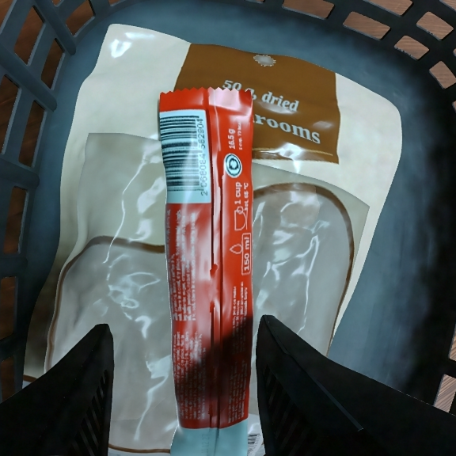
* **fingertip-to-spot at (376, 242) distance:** 117 mm
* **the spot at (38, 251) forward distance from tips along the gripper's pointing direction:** 46 mm
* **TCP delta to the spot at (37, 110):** Left 83 mm, up 69 mm, forward 114 mm
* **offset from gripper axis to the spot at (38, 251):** Left 63 mm, up 9 mm
